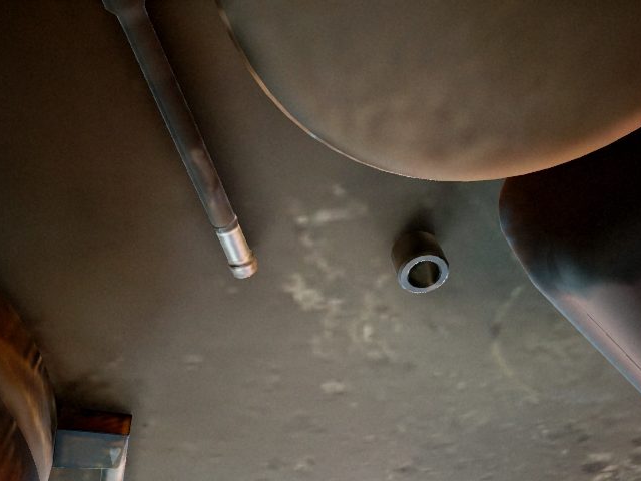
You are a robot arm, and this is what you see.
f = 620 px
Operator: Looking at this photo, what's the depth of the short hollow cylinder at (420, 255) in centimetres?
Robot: 30.1 centimeters
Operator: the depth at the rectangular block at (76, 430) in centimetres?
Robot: 35.2 centimeters
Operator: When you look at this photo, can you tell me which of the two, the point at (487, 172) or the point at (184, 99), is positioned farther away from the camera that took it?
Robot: The point at (184, 99)
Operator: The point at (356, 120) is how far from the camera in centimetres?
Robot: 13.4 centimeters
